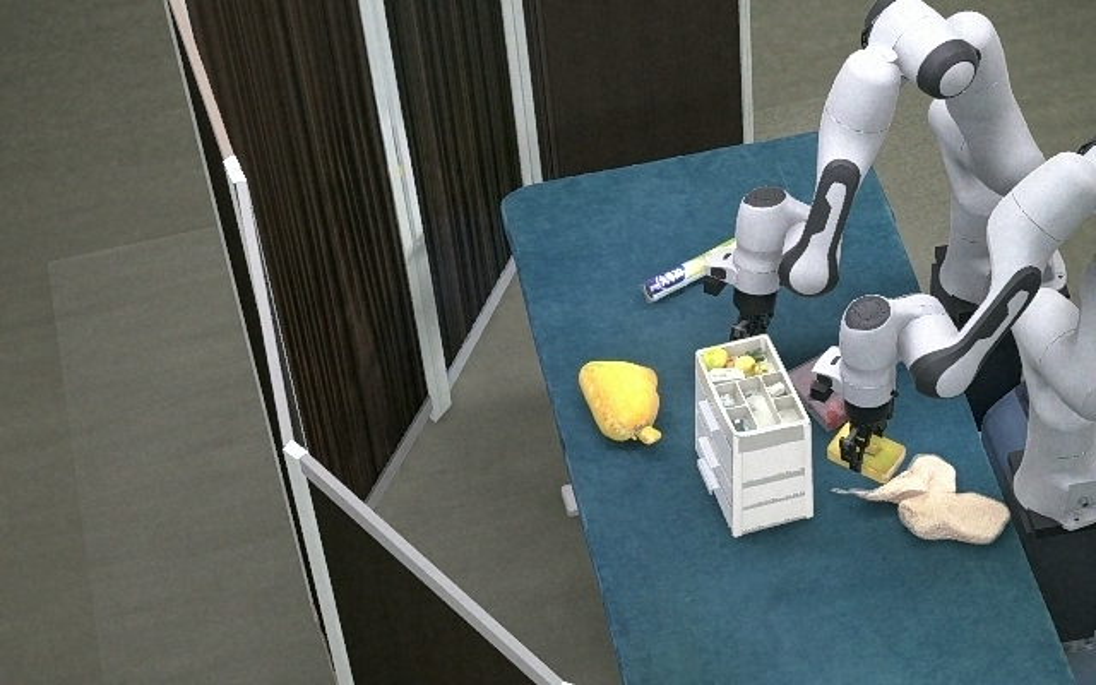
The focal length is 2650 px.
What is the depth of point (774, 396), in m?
4.364
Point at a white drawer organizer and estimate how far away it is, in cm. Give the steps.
Position in the image: (738, 476)
Opposite edges: (730, 342), (774, 525)
Size in pixels = sqrt((774 - 730)^2 + (525 - 342)^2) = 188 px
Actual size: about 31.7 cm
Distance from the camera = focal length * actual size / size in pixels = 2650 * 31.7 / 188 = 446.8 cm
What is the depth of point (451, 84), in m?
5.297
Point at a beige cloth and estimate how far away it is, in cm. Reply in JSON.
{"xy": [918, 511], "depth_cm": 440.3}
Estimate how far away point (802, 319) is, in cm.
477.1
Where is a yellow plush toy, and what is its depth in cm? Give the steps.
Position in the image: (624, 384)
Opposite edges: (587, 402), (659, 402)
Size in pixels = 659 - 587 = 72 px
Actual size: about 12.6 cm
Distance from the camera = focal length * actual size / size in pixels = 2650 * 12.6 / 72 = 463.8 cm
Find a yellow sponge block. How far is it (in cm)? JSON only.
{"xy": [875, 471], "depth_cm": 425.1}
